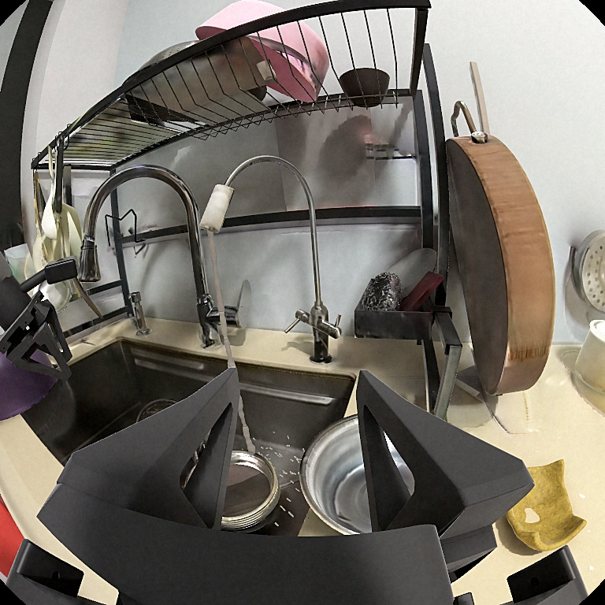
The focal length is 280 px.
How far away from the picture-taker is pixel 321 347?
476 mm

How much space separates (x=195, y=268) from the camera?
1.708 feet

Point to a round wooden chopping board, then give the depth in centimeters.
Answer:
(502, 249), 17.1 centimeters

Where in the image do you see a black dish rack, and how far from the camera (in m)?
(209,42), 0.223 m

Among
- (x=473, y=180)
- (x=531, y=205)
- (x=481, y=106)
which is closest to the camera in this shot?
(x=531, y=205)

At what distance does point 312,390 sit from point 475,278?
12.86 inches

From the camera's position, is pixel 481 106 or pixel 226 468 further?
pixel 481 106

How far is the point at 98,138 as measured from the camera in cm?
42.3

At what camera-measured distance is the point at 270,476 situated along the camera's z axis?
404 mm

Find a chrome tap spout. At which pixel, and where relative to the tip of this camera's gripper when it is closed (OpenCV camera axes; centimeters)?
(114, 180), offset (-34.0, -25.4, 28.9)

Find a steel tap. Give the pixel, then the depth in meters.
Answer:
(322,345), 0.475 meters

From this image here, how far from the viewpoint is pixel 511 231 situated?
6.55 inches

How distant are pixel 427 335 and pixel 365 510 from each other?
0.204 metres

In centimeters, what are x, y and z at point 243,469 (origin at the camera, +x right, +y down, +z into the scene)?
(-10.5, 29.8, 43.7)

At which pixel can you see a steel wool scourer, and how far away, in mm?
(388, 286), 356 mm

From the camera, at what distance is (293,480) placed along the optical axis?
1.555 feet

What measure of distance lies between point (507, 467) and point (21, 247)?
92.9 centimetres

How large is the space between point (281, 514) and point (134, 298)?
60.1 cm

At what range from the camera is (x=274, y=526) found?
1.216 ft

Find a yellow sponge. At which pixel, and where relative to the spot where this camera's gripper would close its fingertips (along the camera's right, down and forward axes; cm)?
(550, 495), offset (23.9, 15.3, 3.6)

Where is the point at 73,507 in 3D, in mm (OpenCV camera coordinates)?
(-40, 36, 28)

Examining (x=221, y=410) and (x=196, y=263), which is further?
(x=196, y=263)

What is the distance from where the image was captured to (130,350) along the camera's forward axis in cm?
65.8
